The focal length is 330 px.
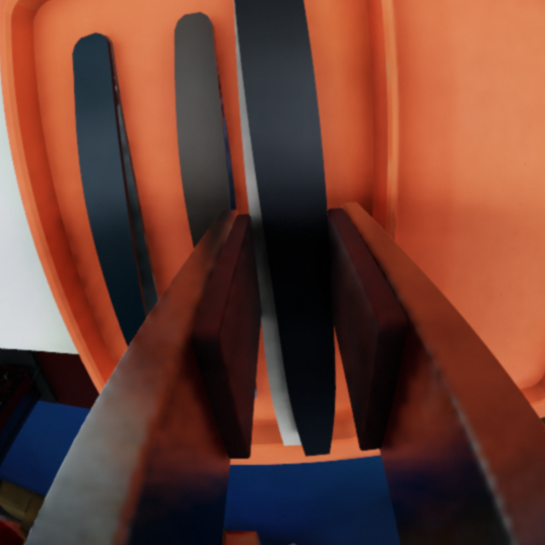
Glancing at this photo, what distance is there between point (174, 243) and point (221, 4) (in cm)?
6.9

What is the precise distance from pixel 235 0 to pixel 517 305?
0.430 feet

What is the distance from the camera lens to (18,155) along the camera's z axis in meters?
0.07

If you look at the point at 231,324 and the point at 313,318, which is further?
the point at 313,318

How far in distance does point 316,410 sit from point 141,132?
0.09 m

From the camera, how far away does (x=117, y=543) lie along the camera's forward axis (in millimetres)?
13

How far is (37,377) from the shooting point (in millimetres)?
710

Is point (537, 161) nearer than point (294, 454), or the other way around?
point (537, 161)

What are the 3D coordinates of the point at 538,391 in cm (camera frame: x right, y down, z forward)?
(13.2, 5.7, 12.1)

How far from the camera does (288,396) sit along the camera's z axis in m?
0.09

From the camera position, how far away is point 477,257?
9.5 cm

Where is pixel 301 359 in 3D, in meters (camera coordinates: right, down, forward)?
(0.007, 0.022, 0.081)

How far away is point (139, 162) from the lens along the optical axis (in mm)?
85

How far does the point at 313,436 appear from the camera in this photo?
0.10 m

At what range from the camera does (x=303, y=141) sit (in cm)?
5.8

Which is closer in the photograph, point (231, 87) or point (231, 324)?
point (231, 324)

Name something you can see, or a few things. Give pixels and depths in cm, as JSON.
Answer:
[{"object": "black narrow utensil", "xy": [297, 268], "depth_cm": 7.0}]

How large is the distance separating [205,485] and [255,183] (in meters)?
0.05
